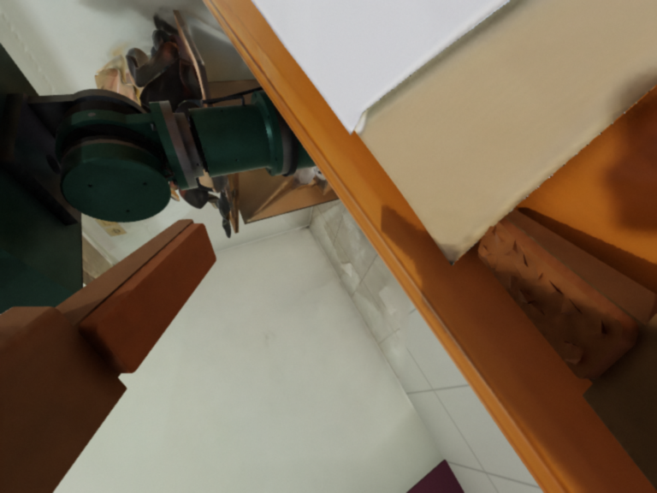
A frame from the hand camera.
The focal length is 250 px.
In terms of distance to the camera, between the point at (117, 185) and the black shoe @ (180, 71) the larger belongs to the black shoe @ (180, 71).
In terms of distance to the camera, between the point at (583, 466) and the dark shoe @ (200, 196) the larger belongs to the dark shoe @ (200, 196).
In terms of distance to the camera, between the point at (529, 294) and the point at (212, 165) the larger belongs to the point at (212, 165).
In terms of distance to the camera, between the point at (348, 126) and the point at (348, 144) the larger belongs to the point at (348, 144).
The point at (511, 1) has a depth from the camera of 0.046 metres.
